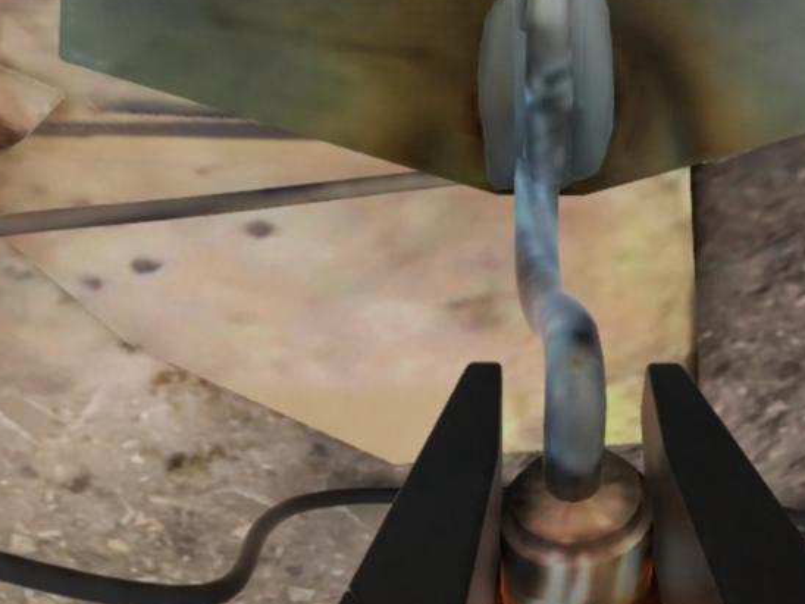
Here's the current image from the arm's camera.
- Fingertips: closer than 20 inches to the black cord at pixel x=191, y=597?
- yes
